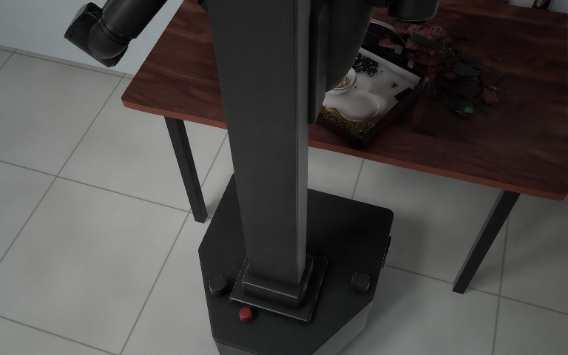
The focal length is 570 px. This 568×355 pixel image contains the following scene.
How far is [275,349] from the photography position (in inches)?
65.33

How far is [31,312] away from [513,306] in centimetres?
171.0

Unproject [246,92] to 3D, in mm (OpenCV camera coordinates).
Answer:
(-67, -153, 1027)

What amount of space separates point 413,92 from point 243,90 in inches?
27.07

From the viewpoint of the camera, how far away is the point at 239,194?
132.7cm

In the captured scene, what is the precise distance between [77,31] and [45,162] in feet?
4.508

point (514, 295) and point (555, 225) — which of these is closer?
point (514, 295)

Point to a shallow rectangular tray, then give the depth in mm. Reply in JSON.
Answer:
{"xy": [370, 101], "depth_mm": 1579}

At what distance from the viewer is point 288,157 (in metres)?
1.146

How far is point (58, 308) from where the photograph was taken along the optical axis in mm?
2049

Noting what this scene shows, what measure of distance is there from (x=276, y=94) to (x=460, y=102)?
0.753 meters

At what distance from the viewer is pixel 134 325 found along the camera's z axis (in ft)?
6.585

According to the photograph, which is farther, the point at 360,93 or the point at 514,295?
the point at 514,295

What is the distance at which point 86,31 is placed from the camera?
3.974ft

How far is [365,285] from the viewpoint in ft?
5.624

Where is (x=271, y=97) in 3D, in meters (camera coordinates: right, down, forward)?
(-0.022, -0.143, 1.016)

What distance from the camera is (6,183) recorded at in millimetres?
2372

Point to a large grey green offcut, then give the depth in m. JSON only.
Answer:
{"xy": [467, 72], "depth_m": 1.617}

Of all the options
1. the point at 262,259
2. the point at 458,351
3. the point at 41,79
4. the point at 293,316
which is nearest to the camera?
the point at 262,259

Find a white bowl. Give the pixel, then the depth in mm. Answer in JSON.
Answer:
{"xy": [335, 90], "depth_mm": 1564}
